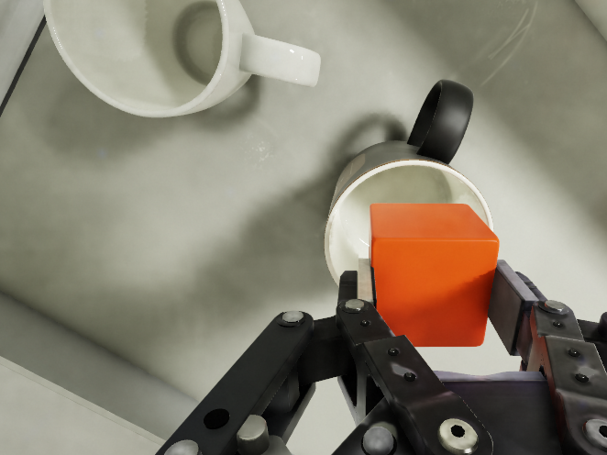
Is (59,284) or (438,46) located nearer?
(438,46)

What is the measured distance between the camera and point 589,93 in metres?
0.244

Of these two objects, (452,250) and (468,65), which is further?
(468,65)

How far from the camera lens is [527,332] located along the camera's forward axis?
0.113 metres

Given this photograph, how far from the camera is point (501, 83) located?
0.250 meters

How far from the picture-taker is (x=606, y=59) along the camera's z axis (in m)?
0.236

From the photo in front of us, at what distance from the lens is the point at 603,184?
26.1 centimetres

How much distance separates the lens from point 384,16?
0.249 metres

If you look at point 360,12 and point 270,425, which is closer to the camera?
point 270,425

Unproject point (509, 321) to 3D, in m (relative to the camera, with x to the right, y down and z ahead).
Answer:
(0.072, 0.033, 0.125)

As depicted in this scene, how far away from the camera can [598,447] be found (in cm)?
5.5

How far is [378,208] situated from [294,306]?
0.169 metres

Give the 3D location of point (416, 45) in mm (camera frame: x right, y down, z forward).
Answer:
(74, -116, 251)

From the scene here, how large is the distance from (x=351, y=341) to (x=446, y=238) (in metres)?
0.062

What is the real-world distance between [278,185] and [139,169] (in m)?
0.097

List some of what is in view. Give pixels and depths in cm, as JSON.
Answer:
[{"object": "red cube", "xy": [440, 281], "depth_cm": 14.5}]

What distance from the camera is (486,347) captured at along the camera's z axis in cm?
31.6

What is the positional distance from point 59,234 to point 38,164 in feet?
0.170
